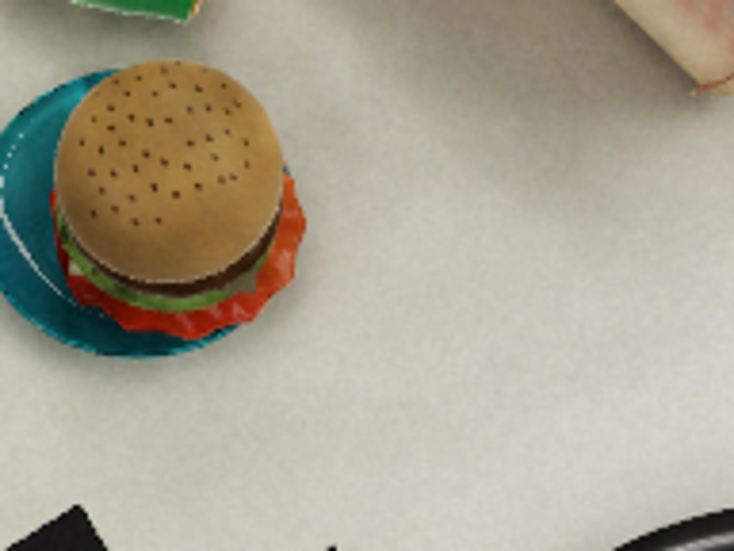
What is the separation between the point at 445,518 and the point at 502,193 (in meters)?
0.111

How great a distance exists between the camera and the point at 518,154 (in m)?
0.684

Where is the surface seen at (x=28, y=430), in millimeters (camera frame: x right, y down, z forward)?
(-102, 47, 630)

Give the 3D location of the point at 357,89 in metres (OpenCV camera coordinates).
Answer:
(-0.003, -0.060, 0.687)

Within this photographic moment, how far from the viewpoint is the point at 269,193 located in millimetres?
605

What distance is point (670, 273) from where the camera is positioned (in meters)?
0.674

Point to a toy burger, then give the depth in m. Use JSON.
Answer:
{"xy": [173, 227], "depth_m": 0.592}

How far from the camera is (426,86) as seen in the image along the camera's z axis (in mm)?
691

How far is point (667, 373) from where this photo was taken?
0.660 metres

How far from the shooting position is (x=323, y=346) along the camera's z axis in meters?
0.651

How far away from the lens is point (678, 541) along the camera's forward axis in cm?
60.6

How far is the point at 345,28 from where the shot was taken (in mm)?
696
